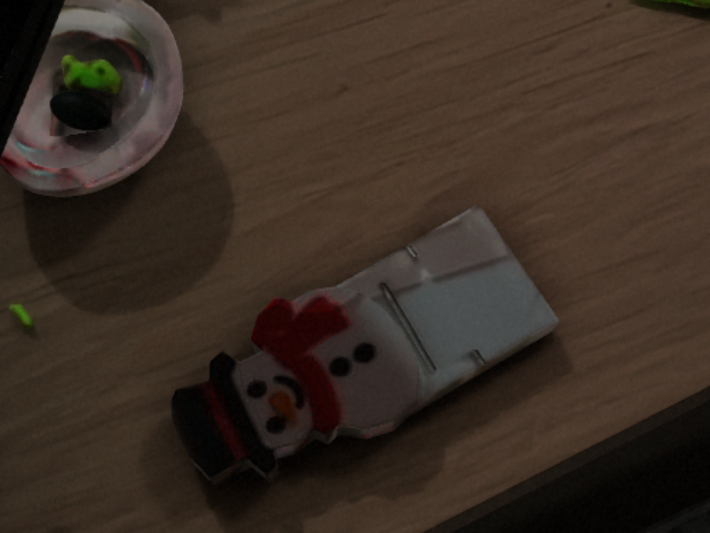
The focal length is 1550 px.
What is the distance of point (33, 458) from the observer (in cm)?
32.8

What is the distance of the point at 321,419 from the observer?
31.7cm

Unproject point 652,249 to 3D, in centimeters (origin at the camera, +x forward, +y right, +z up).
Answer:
(33.9, 6.5, 0.4)

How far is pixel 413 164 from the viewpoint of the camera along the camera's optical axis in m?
0.346

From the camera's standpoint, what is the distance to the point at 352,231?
1.122 feet

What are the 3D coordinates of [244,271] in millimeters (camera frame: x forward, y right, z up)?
(340, -24, -1)

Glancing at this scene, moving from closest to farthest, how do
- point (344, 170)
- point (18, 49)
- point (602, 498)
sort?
point (18, 49)
point (344, 170)
point (602, 498)

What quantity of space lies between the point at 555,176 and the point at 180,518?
0.110m

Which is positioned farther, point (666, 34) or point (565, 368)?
point (666, 34)

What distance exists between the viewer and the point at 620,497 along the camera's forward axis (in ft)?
3.484

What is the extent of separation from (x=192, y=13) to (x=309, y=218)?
0.057 m

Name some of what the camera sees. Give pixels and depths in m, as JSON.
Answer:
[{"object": "green scrap", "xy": [101, 79], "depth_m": 0.334}, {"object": "snowman", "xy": [377, 331], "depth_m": 0.322}]

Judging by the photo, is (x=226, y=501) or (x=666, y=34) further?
(x=666, y=34)

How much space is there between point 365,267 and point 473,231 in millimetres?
26

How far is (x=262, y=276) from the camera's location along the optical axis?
1.113ft

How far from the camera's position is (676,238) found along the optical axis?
13.39 inches

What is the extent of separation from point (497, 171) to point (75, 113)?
0.305 ft

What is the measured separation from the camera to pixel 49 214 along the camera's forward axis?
13.56 inches
